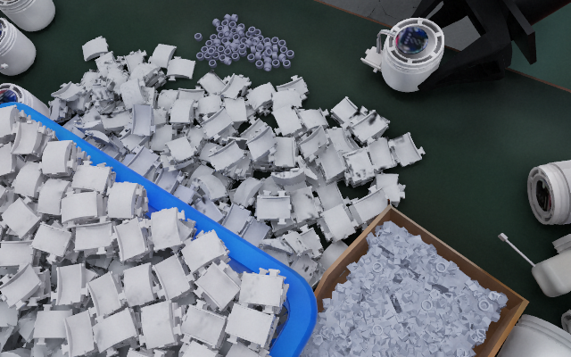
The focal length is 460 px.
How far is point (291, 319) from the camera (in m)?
0.347
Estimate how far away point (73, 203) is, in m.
0.370
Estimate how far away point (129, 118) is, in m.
0.494
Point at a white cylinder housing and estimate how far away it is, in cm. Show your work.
Location: (419, 49)
Opposite edges: (383, 29), (432, 72)
Size in the image = sqrt((432 - 383)**2 + (72 - 29)**2) = 65 px
Real size ~ 6.1 cm
Depth = focal length * real size / size in the image = 460 * 6.1 / 65 = 43.2 cm
